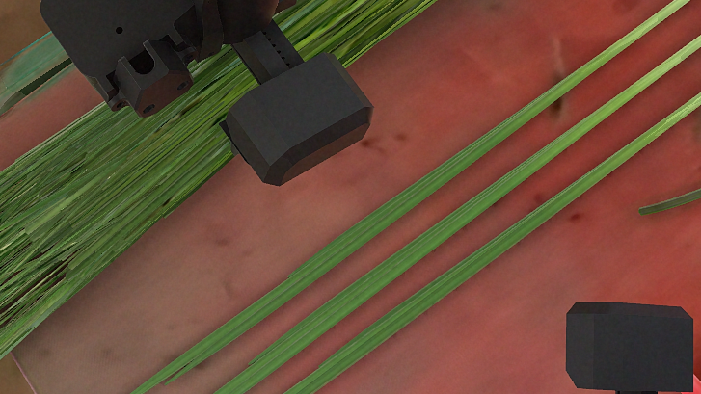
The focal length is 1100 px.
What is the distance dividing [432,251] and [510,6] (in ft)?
0.501

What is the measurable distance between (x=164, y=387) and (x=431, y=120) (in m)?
0.219

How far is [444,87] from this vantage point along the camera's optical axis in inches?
25.42

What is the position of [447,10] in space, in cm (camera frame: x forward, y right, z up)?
(65.2, 5.8, 11.1)

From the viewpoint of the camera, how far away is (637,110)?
0.632m

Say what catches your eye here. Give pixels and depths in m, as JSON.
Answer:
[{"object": "green onion stalk", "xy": [256, 312], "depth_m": 0.634}]

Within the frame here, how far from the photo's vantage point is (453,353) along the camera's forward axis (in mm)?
624

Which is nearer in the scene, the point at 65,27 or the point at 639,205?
the point at 65,27

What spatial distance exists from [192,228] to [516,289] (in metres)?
0.192

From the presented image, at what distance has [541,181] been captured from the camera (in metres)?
0.632

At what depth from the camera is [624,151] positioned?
2.052 ft

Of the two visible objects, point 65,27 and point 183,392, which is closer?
point 65,27

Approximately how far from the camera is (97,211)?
61.1cm

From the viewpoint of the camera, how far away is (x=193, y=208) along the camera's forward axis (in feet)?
2.133

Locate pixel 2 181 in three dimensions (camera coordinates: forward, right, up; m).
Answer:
(0.624, -0.197, 0.009)

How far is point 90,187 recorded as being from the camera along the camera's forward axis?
608 millimetres

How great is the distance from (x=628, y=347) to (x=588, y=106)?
19.4 cm

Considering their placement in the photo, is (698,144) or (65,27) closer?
(65,27)
